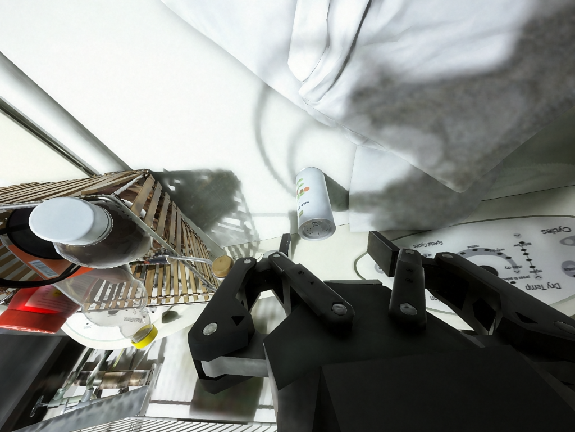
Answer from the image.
(1) I'd like to know how much farther the spot at (x=243, y=27) is than the spot at (x=411, y=13) from where the camera is.
Solution: 38 millimeters
(2) Find the depth of the wooden slat basket at (x=97, y=188).
Solution: 135 millimeters
(3) What's the depth to the spot at (x=227, y=331)?
Solution: 65 millimeters
(4) What's nearer the camera in this picture, the spot at (x=195, y=125) or the spot at (x=434, y=128)?
Solution: the spot at (x=434, y=128)
(5) Depth estimate for the spot at (x=557, y=107), please.
Solution: 98 millimeters
(6) Say how far the spot at (x=557, y=107) is from the wooden slat basket at (x=97, y=188).
Solution: 302 millimeters
(7) what's the real distance the spot at (x=195, y=125) to the spot at (x=560, y=241)
Solution: 505 millimeters
